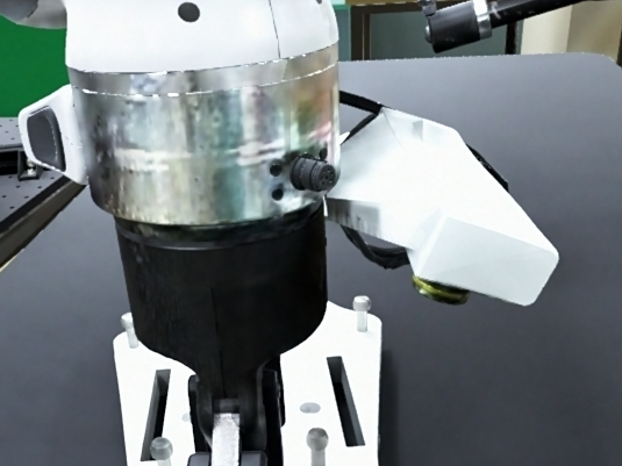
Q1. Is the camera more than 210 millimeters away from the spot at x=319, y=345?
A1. yes

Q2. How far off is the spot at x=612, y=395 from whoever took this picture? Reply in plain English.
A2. Relative to the camera, the spot at x=612, y=395 sits at a depth of 470 millimeters.

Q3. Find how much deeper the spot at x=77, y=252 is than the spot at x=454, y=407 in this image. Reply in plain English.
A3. Along the viewing axis, the spot at x=77, y=252 lies beyond the spot at x=454, y=407 by 227 millimeters.

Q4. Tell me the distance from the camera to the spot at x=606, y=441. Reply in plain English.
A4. Seen from the camera, the spot at x=606, y=441 lies at a depth of 433 millimeters.

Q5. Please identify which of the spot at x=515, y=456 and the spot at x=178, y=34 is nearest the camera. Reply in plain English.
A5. Between the spot at x=515, y=456 and the spot at x=178, y=34, the one that comes first in depth is the spot at x=178, y=34.

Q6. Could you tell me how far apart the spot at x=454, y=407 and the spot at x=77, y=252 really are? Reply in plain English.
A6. The spot at x=454, y=407 and the spot at x=77, y=252 sit about 403 millimeters from each other.

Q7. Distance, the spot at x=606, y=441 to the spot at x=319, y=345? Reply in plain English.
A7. In the real scene, the spot at x=606, y=441 and the spot at x=319, y=345 are separated by 182 millimeters, point to point.

